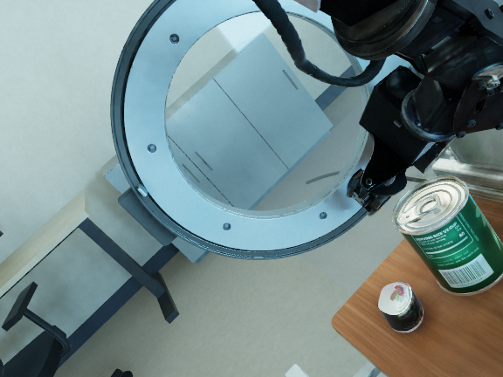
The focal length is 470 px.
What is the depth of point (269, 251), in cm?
41.6
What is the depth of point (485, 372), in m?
0.344
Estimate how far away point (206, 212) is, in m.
0.391
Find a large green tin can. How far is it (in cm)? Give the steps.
Pixel: (445, 207)
Endpoints: (415, 185), (491, 287)
Apparent size = √((491 - 415)² + (287 - 185)²) = 127 px
True size ≈ 10.6 cm
Distance = focal length × true size / apparent size = 470 × 10.6 / 127 = 39.2 cm
